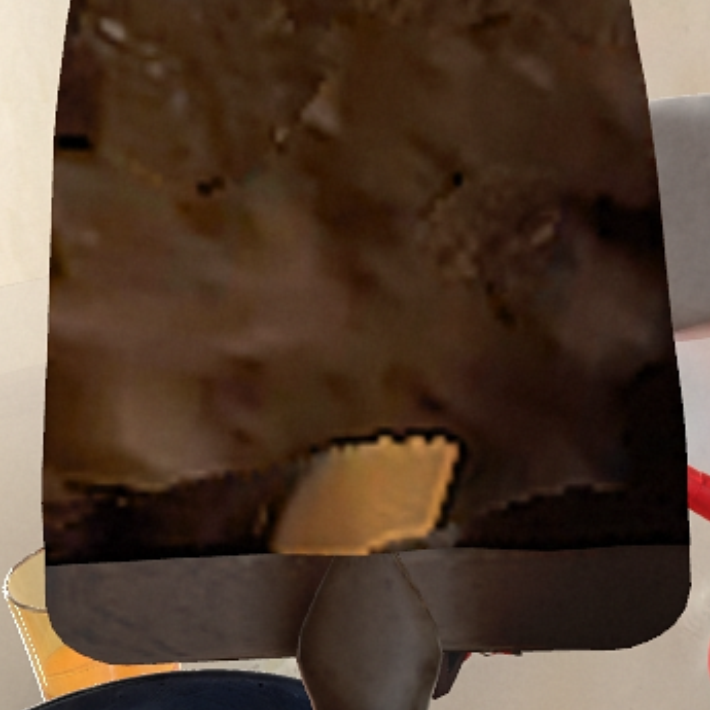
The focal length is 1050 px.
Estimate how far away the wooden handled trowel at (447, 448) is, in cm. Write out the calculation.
Actual size ~ 5.9 cm
Endpoints: (43, 448), (687, 448)
Apparent size = 687 - 43 = 644 px
Distance = focal length * actual size / apparent size = 1050 * 5.9 / 644 = 9.6 cm
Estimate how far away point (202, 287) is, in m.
0.101
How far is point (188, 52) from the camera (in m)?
0.102
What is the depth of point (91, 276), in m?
0.098
